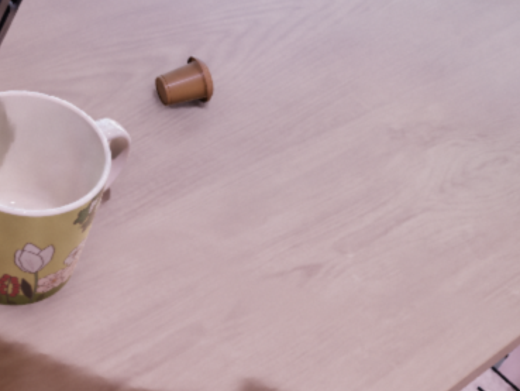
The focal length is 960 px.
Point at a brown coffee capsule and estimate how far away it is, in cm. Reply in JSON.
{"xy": [175, 82], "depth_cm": 60.7}
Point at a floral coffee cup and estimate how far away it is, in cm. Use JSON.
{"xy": [50, 154], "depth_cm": 50.7}
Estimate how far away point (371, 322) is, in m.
0.53
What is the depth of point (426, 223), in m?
0.59
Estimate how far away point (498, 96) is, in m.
0.70
